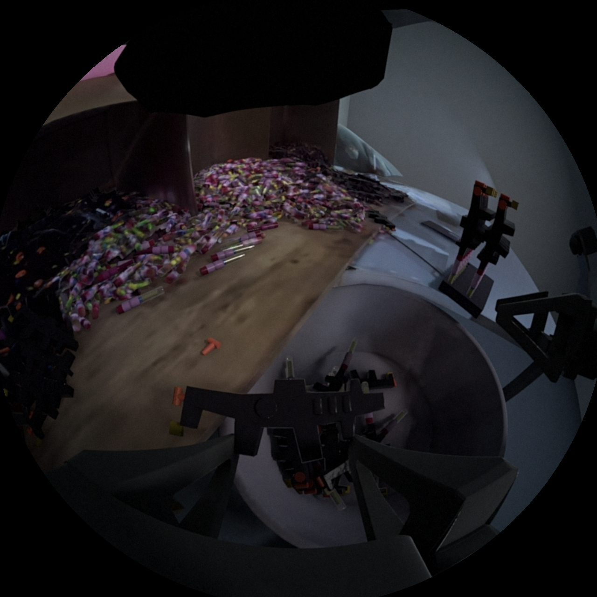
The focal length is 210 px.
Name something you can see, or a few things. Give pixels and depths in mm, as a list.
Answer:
- small black toy gun (291,400): 93 mm

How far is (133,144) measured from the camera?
0.33 m

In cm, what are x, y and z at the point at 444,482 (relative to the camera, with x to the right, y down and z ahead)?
(2.9, 3.7, 2.4)

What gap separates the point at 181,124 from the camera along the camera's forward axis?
0.837ft

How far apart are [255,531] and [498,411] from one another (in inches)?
32.19

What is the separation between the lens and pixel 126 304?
0.613 feet

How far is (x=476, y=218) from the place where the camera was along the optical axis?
18.9cm

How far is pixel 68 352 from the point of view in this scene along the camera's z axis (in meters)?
0.12

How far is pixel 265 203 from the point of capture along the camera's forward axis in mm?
384

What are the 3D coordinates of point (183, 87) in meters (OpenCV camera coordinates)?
(-0.010, -0.018, 0.010)

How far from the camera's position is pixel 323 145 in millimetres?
866

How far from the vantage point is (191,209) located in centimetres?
37.1

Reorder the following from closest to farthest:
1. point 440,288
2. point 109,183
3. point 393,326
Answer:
point 440,288 < point 393,326 < point 109,183

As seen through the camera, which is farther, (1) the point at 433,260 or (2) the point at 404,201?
(2) the point at 404,201

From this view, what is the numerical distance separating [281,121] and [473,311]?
1215 mm

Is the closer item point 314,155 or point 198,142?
point 198,142

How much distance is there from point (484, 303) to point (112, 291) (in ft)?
1.67

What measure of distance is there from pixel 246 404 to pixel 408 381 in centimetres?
31.6
